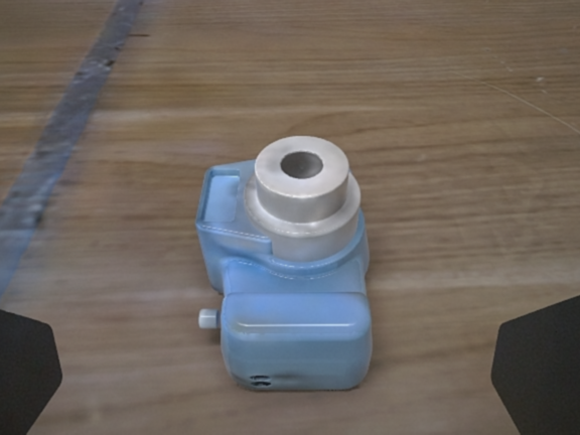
[request] Please report the distance between the lens and the surface at 347,31. Tell me briefly.
[reply] Estimated at 297 millimetres.
[request] I need the actual distance from the surface at 57,69 to the surface at 364,434, not the on-screen one. Tell me briefly.
[reply] Looks like 253 millimetres.
[request] Checking: how far is the surface at 39,304 from my camera right now? Tell me briefly.
[reply] It's about 163 millimetres away.
[request] How far off is the surface at 22,100 from the surface at 39,304? Tell me briefly.
[reply] Approximately 138 millimetres.
[request] If I'm looking through this camera, how far away is the surface at 57,69? Tell me briefly.
[reply] 271 millimetres.
